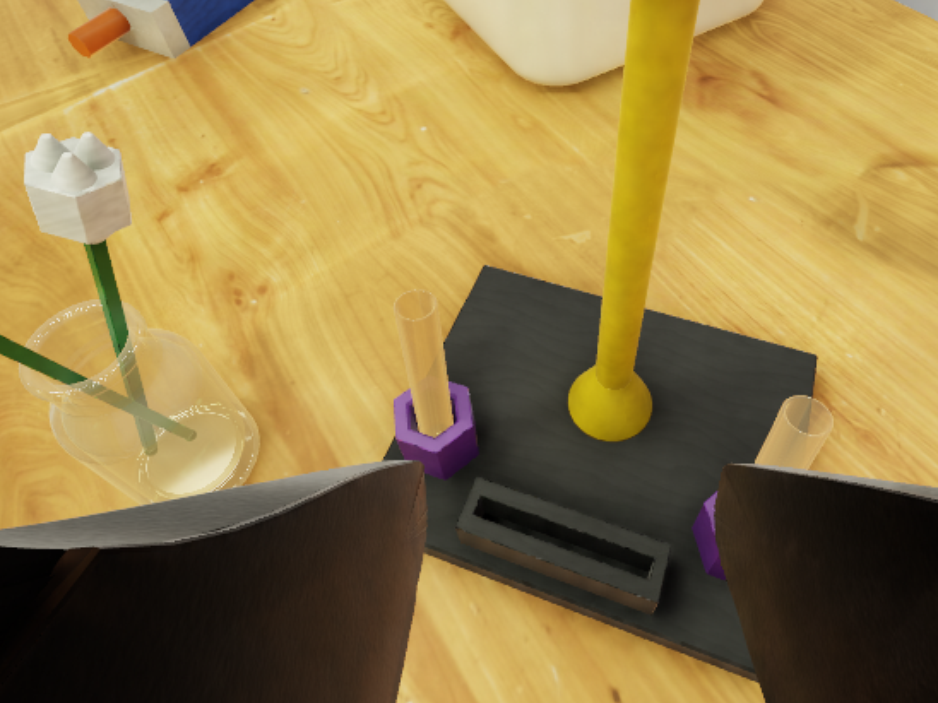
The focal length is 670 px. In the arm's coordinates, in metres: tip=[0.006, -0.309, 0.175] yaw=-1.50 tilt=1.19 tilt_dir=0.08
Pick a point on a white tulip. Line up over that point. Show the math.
White tulip: pixel (94, 202)
Where the gripper would land: (565, 651)
Gap right in the picture ≈ -0.109 m
Gap up in the picture ≈ 0.073 m
Picture right, in the arm's axes = (cos(yaw), sin(yaw)) = (cos(-1.50), sin(-1.50)) = (0.071, -0.997)
Picture up, in the arm's axes = (-sin(yaw), cos(yaw)) = (0.997, 0.071)
Move = gap right × picture right + gap up × picture up = -0.109 × (0.071, -0.997) + 0.073 × (0.997, 0.071) = (0.065, 0.114) m
Goal = tip + move = (0.006, -0.309) + (0.065, 0.114) = (0.071, -0.195) m
Distance to move = √(0.065² + 0.114²) = 0.131 m
Lined up before moving (within 0.02 m)? 0.131 ≥ 0.02, so no
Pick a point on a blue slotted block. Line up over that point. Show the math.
Blue slotted block: pixel (204, 14)
Where the gripper would land: (565, 651)
Gap right in the picture ≈ -0.220 m
Gap up in the picture ≈ 0.363 m
Picture right, in the arm's axes = (cos(yaw), sin(yaw)) = (cos(-1.50), sin(-1.50)) = (0.071, -0.997)
Picture up, in the arm's axes = (-sin(yaw), cos(yaw)) = (0.997, 0.071)
Move = gap right × picture right + gap up × picture up = -0.220 × (0.071, -0.997) + 0.363 × (0.997, 0.071) = (0.346, 0.245) m
Goal = tip + move = (0.006, -0.309) + (0.346, 0.245) = (0.352, -0.064) m
Distance to move = √(0.346² + 0.245²) = 0.424 m
Lined up before moving (within 0.02 m)? 0.424 ≥ 0.02, so no
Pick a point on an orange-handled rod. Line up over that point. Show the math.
Orange-handled rod: pixel (79, 38)
Where the gripper would land: (565, 651)
Gap right in the picture ≈ -0.275 m
Gap up in the picture ≈ 0.319 m
Picture right, in the arm's axes = (cos(yaw), sin(yaw)) = (cos(-1.50), sin(-1.50)) = (0.071, -0.997)
Picture up, in the arm's axes = (-sin(yaw), cos(yaw)) = (0.997, 0.071)
Move = gap right × picture right + gap up × picture up = -0.275 × (0.071, -0.997) + 0.319 × (0.997, 0.071) = (0.299, 0.297) m
Goal = tip + move = (0.006, -0.309) + (0.299, 0.297) = (0.305, -0.012) m
Distance to move = √(0.299² + 0.297²) = 0.421 m
Lined up before moving (within 0.02 m)? 0.421 ≥ 0.02, so no
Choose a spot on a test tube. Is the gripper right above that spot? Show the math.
Test tube: pixel (800, 426)
Where the gripper would land: (565, 651)
Gap right in the picture ≈ 0.063 m
Gap up in the picture ≈ 0.041 m
Picture right, in the arm's axes = (cos(yaw), sin(yaw)) = (cos(-1.50), sin(-1.50)) = (0.071, -0.997)
Picture up, in the arm's axes = (-sin(yaw), cos(yaw)) = (0.997, 0.071)
Move = gap right × picture right + gap up × picture up = 0.063 × (0.071, -0.997) + 0.041 × (0.997, 0.071) = (0.045, -0.060) m
Goal = tip + move = (0.006, -0.309) + (0.045, -0.060) = (0.051, -0.369) m
Distance to move = √(0.045² + (-0.060)²) = 0.075 m
Lined up (within 0.02 m)? 0.075 ≥ 0.02, so no
